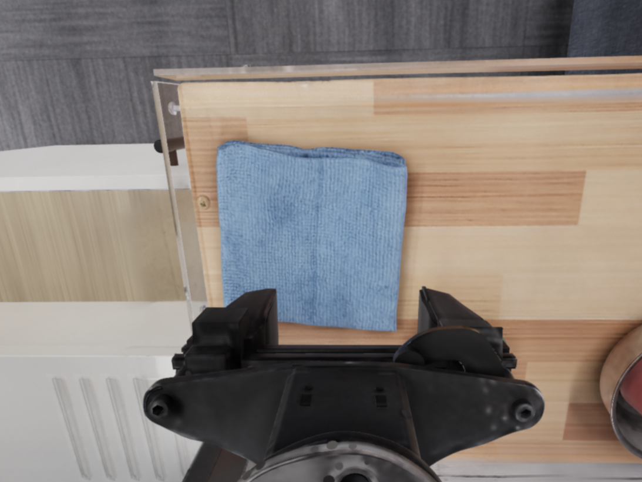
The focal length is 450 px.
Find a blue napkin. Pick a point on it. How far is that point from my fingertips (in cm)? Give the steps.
Where the fingertips would meet: at (348, 314), depth ≈ 17.7 cm
Blue napkin: at (307, 236), depth ≈ 25.9 cm
Ahead = object depth - fingertip depth = 25.9 - 17.7 = 8.2 cm
Right of the fingertips ≈ -2.4 cm
Down from the fingertips ≈ -3.8 cm
Distance = sqrt(ahead^2 + right^2 + down^2) = sqrt(8.2^2 + (-2.4)^2 + (-3.8)^2) = 9.4 cm
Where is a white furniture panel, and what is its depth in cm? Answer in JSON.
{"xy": [39, 175], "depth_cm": 38.8}
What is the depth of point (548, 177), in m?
0.251
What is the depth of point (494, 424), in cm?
11.5
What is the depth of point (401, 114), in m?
0.243
